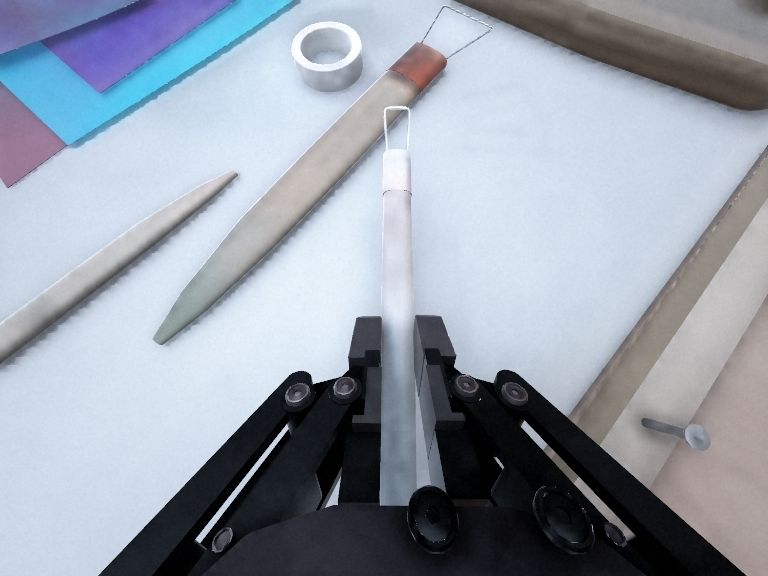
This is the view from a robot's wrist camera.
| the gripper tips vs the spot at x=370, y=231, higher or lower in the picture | lower |
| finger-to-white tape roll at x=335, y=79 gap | 6.6 inches |
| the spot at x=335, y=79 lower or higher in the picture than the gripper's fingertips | higher |
